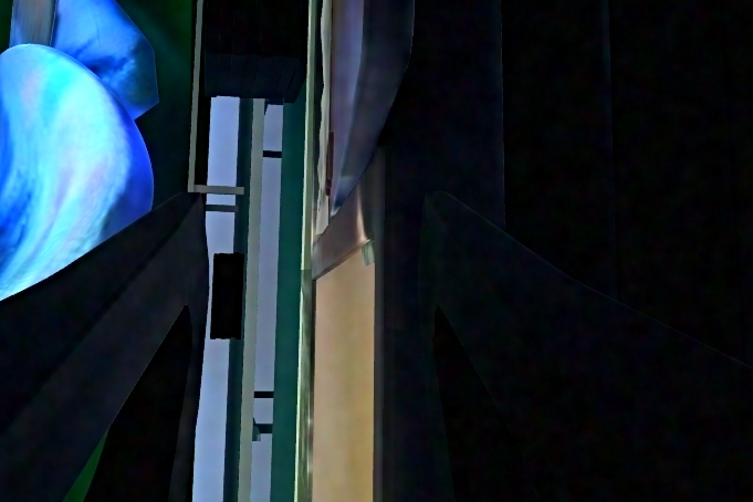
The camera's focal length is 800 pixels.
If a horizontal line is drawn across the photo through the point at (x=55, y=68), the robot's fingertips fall below it.
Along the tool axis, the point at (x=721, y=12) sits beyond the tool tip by 3.4 inches.
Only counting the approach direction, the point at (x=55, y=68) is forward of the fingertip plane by 12.7 inches.
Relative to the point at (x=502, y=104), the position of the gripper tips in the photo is lower.
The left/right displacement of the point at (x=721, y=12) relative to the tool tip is 3.5 inches to the right.
